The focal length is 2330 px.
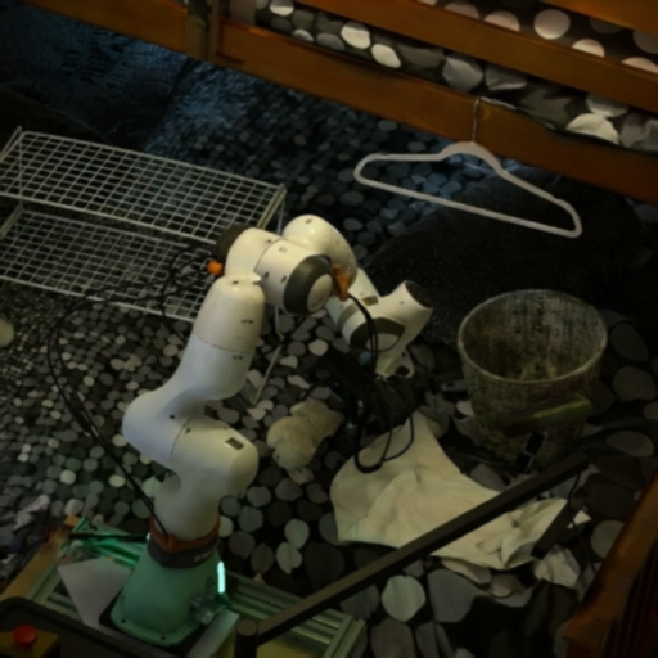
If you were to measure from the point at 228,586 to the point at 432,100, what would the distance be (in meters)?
0.950

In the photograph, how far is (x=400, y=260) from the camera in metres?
4.843

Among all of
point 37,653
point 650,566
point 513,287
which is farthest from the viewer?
point 513,287

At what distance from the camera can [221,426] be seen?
154.29 inches

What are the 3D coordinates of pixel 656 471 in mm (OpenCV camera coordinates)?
(605, 263, 4318)

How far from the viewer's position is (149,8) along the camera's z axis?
4399mm

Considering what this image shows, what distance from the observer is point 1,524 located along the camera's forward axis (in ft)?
14.712

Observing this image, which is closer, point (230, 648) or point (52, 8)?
point (230, 648)

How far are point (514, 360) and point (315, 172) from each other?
87.8cm

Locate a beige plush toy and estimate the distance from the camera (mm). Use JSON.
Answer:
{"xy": [305, 428], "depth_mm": 4448}

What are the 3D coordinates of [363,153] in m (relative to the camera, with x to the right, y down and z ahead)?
(0.078, -0.401, 5.336)

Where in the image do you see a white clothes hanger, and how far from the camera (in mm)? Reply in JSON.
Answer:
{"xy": [478, 152], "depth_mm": 4246}

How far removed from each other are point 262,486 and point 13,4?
177.3 cm

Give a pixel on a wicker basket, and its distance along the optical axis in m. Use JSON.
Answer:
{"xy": [501, 395], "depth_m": 4.353}

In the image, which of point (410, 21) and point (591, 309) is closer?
point (410, 21)

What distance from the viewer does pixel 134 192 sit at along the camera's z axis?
514.9 cm

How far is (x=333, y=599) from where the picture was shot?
3.477m

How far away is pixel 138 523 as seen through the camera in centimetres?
440.6

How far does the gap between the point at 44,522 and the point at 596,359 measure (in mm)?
1065

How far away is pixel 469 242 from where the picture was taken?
485.2 cm
